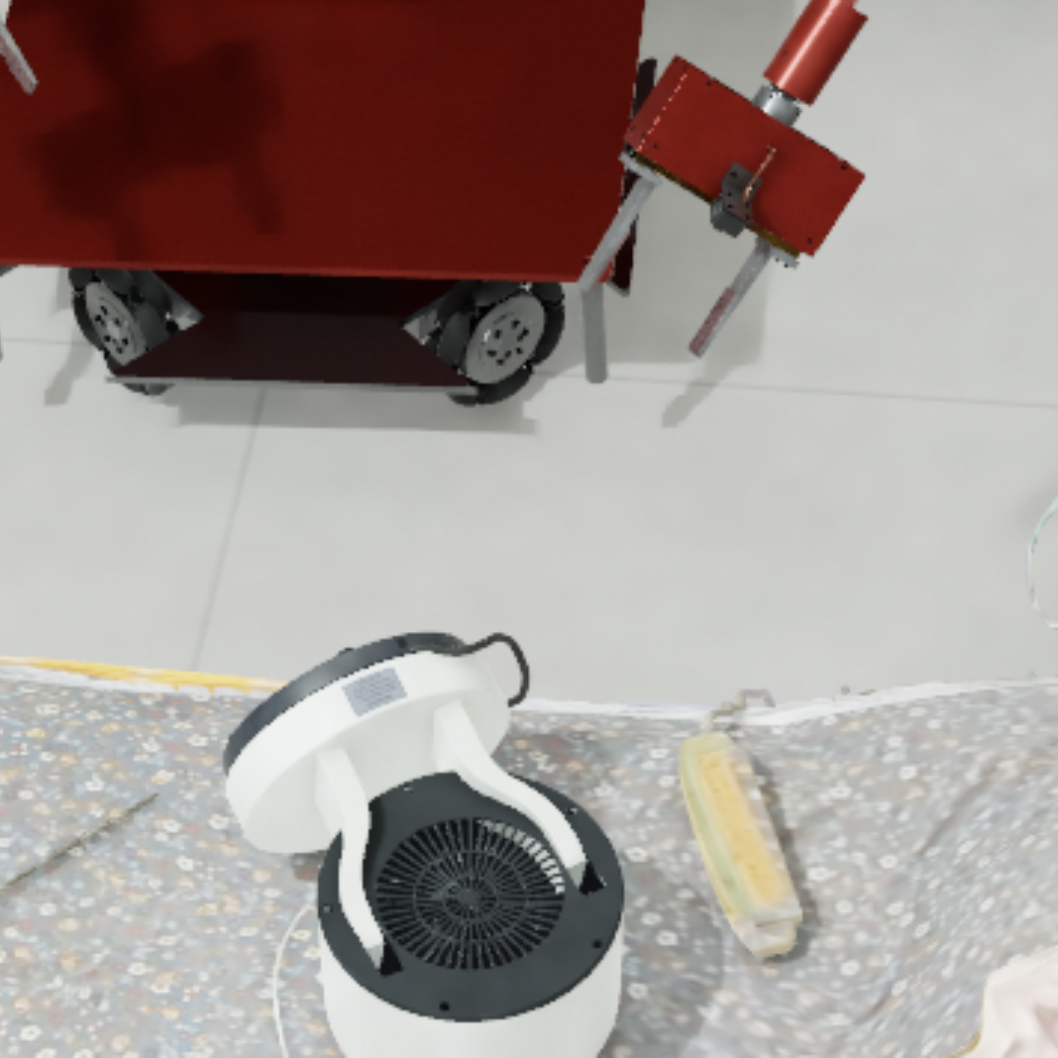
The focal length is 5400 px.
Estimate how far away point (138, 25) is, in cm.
476.9
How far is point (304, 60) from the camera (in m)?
4.73
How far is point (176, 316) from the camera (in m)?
4.78
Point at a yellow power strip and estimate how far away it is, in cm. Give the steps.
Location: (726, 792)
Opposite edges: (702, 857), (775, 832)
Apparent size = sqrt((775 - 702)**2 + (857 - 832)**2) = 77 px
Actual size ~ 5.3 cm
Distance = focal length * actual size / apparent size = 5400 * 5.3 / 77 = 371.7 cm
